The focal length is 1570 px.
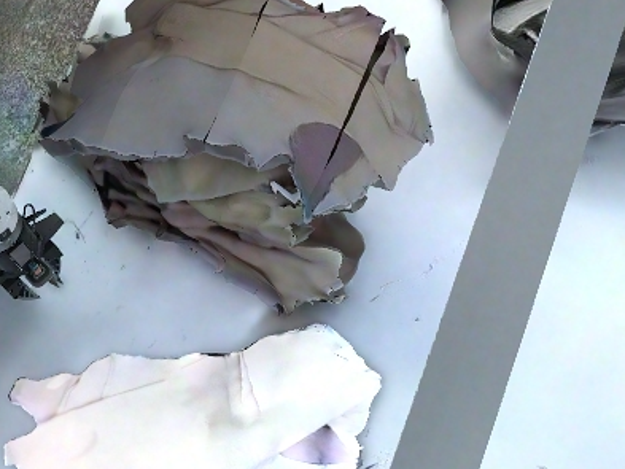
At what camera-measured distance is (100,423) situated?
2.389m

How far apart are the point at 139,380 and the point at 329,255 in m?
0.358

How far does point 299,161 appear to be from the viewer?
7.155 feet

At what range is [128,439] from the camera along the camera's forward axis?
238.1 cm

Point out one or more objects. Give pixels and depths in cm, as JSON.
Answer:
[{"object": "flat crumpled sheet", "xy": [226, 412], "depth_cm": 239.9}]

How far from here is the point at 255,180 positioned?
7.330 feet

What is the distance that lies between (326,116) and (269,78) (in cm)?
9.7

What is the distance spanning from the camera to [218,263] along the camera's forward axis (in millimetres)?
2467

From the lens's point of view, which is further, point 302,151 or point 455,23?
point 455,23

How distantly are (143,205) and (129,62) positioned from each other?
0.840 feet

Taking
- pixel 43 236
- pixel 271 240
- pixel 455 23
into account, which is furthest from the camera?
pixel 455 23

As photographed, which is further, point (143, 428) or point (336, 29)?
point (143, 428)

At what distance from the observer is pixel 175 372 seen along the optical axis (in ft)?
7.941

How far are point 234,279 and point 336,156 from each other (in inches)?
14.73

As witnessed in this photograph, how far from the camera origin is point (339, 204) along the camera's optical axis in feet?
7.214

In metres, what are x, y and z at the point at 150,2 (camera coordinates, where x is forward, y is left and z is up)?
(2.386, 0.246, 0.351)

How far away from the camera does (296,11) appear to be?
223.9cm

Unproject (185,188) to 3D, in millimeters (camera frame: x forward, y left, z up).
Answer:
(2232, 181, 66)
